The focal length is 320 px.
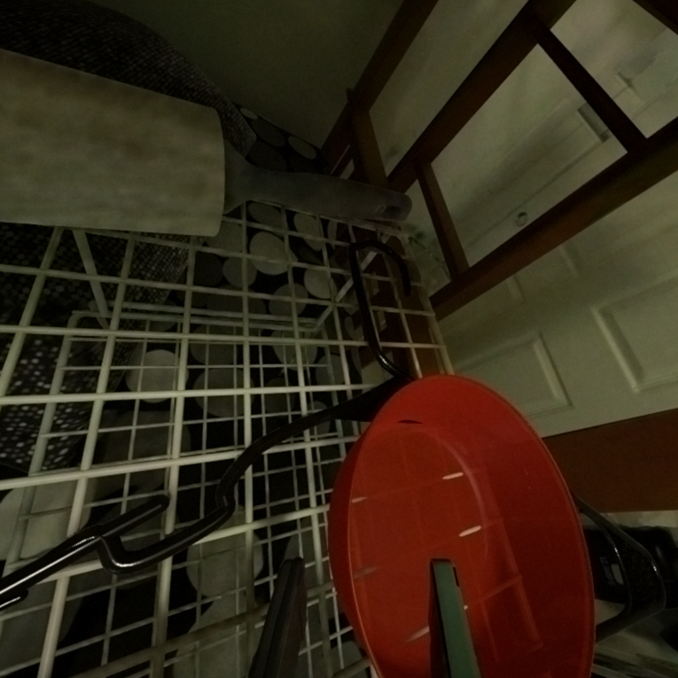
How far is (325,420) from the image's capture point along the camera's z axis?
16.2 cm

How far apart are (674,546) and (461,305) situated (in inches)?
59.60

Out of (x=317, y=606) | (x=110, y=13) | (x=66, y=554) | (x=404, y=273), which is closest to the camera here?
(x=66, y=554)

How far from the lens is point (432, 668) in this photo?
0.290ft

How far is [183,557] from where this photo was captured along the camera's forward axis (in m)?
0.411

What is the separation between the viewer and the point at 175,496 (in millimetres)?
132

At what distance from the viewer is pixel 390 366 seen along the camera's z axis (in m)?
0.188

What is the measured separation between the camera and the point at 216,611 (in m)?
0.403

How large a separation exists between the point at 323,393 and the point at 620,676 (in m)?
1.562

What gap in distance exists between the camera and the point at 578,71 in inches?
14.73

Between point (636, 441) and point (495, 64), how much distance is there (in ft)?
2.111

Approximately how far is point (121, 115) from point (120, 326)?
0.326m

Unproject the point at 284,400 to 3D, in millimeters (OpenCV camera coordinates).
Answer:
(-86, 95, 555)

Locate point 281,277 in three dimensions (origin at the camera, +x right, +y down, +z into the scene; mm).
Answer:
(-108, -127, 633)

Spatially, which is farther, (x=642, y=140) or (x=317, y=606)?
(x=317, y=606)

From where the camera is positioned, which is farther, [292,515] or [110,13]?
[110,13]

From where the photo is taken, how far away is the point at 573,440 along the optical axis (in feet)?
1.044
